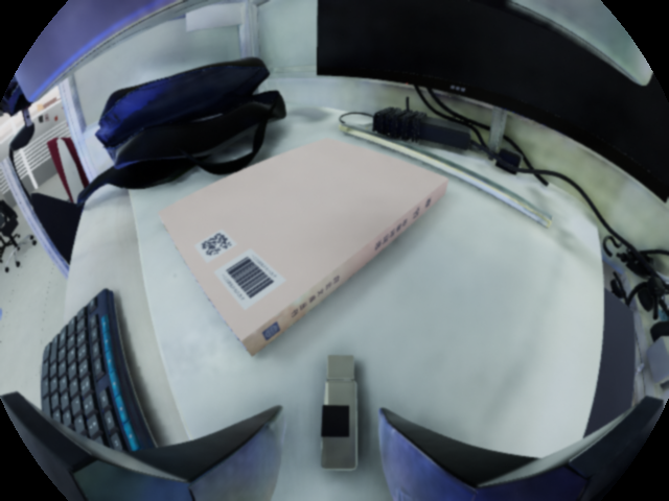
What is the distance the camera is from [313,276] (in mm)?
127

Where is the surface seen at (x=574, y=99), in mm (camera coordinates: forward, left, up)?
(132, -233, 147)

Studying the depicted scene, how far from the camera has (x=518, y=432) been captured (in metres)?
0.07

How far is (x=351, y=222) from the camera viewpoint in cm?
15.9

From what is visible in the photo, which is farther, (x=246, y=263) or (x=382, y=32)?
(x=382, y=32)

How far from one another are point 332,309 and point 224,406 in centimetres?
7.5

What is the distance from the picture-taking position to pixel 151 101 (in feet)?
0.83

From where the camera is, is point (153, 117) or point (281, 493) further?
point (153, 117)

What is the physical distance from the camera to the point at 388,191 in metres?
0.19

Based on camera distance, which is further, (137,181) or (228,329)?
(137,181)

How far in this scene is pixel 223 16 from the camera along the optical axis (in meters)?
0.47

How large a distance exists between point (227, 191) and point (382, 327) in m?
0.16

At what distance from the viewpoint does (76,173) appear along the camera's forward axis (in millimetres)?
957

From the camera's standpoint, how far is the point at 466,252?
0.531ft

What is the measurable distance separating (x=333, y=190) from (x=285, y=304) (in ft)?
0.35

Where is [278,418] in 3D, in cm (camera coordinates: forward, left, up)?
(6.7, 1.8, -5.3)

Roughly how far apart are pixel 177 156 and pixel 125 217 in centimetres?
19.5
